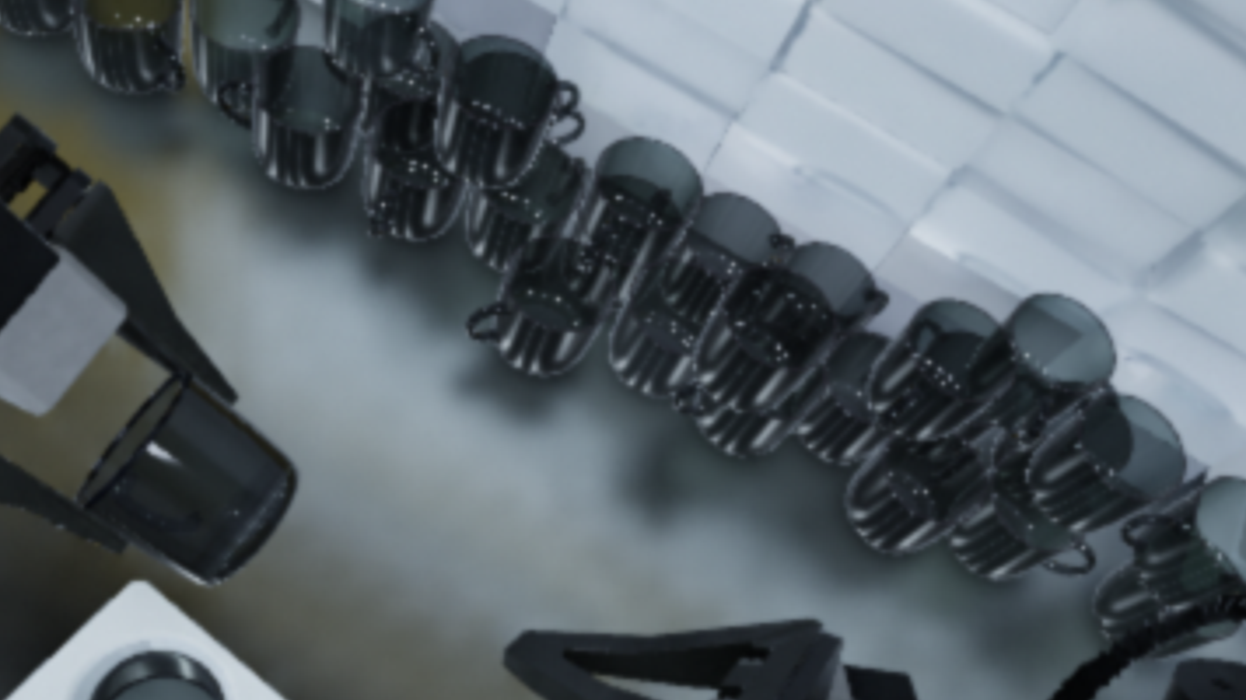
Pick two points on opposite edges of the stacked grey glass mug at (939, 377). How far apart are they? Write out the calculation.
Actual size ≈ 4.9 cm
Opposite edges: (898, 336), (976, 414)
Size in pixels = √((976 - 898)² + (414 - 336)²) = 110 px
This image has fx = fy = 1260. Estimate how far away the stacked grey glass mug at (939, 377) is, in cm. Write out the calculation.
Distance from the camera = focal length · actual size / size in pixels = 1260 · 4.9 / 110 = 56.1 cm
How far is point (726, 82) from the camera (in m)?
0.608
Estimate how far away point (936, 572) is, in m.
0.636
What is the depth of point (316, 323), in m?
0.611
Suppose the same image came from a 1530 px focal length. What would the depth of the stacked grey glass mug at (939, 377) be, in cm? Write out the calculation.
Distance from the camera = focal length · actual size / size in pixels = 1530 · 4.9 / 110 = 68.2 cm
